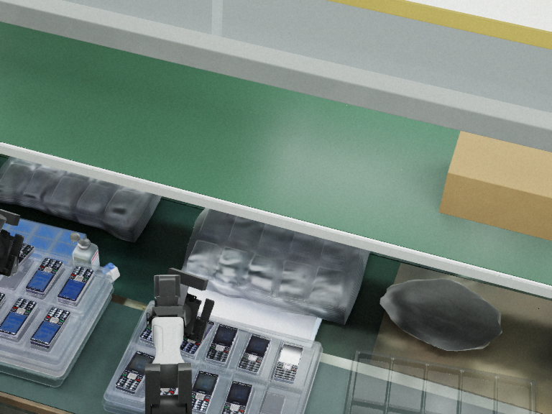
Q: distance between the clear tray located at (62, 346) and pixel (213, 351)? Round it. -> 0.4 meters.
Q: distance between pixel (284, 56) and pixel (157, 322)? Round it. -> 0.7 meters.
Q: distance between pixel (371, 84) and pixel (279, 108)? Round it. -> 0.8 meters.
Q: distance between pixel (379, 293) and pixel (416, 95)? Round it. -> 1.1 meters.
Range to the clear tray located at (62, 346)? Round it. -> 2.4 meters.
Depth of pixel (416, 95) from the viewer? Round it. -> 1.8 meters.
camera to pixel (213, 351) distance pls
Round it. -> 2.5 meters.
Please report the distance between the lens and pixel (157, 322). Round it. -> 2.2 meters.
